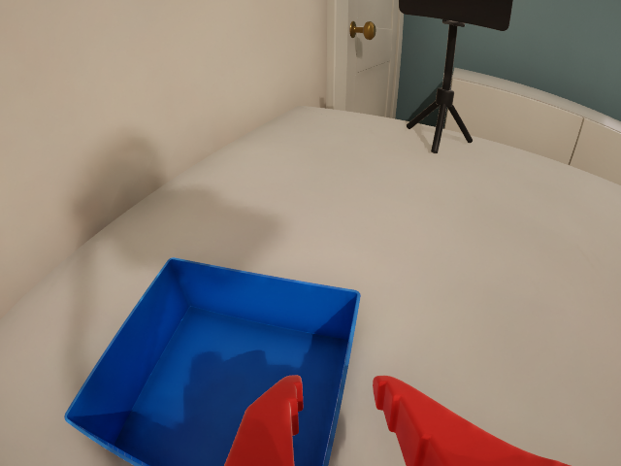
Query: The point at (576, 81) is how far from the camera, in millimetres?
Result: It's about 946 mm away.
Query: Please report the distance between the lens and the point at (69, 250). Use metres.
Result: Around 0.232 m.
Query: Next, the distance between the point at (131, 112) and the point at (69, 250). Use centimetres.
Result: Looks like 14.7 cm.
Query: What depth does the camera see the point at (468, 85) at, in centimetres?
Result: Roughly 88.1 cm.
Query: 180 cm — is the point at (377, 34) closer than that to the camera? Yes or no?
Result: Yes
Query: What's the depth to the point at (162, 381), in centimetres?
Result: About 14.7 cm.
